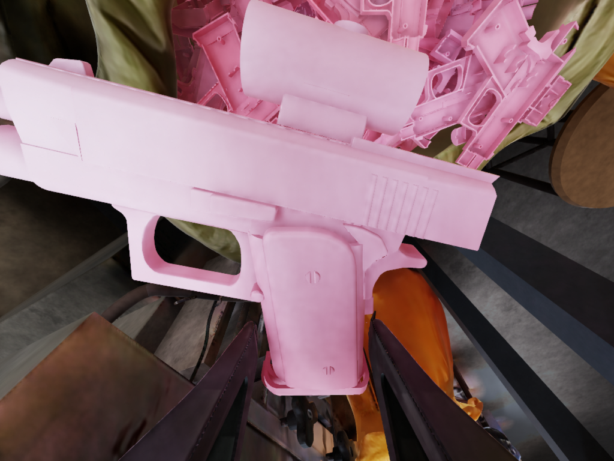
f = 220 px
the point at column 578, row 31 depth beyond the point at column 400, row 259 (centimetres): 14.0
the point at column 506, row 253 depth beyond the pink toy gun at pixel column 363, row 211 (centimetres): 21.3
the point at column 512, row 359 depth beyond the point at column 263, row 239 (centimetres): 39.6
the point at column 491, row 307 depth beyond the point at column 127, row 144 (centimetres): 123.3
direct distance the point at column 400, row 259–the pink toy gun at pixel column 363, row 211 (centimetres): 2.3
